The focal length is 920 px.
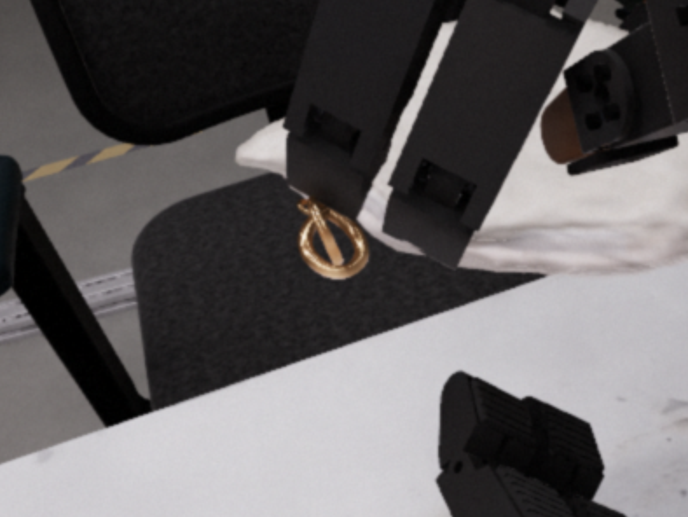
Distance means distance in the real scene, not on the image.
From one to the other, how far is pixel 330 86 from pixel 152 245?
0.85m

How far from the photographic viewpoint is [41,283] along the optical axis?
75.4 centimetres

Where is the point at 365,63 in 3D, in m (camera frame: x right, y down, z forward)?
(0.005, -0.045, 0.219)

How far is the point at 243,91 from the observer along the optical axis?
110.9 cm

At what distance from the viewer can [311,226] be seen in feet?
0.87

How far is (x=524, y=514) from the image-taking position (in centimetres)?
22.5

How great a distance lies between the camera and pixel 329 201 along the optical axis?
263mm

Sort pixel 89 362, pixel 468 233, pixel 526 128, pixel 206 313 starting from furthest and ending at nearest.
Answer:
pixel 206 313 → pixel 89 362 → pixel 468 233 → pixel 526 128

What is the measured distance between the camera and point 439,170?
224mm

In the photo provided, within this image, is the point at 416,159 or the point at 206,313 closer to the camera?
the point at 416,159

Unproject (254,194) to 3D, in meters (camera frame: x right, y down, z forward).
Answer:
(-0.104, -0.074, 1.093)

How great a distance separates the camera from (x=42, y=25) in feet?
3.17

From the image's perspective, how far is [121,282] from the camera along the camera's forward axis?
172.7 centimetres

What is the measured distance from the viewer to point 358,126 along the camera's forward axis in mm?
229

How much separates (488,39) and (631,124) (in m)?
0.04

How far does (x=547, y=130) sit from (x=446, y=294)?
645mm

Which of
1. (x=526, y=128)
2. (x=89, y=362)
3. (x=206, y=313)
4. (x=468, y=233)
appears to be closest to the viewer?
(x=526, y=128)

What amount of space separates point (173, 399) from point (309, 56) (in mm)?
658

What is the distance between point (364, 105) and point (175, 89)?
34.92 inches

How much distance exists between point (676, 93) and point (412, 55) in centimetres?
6.7

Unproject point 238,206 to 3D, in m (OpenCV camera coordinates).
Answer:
(-0.120, -0.058, 1.078)

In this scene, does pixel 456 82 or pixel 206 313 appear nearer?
pixel 456 82

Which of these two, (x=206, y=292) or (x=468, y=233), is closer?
(x=468, y=233)
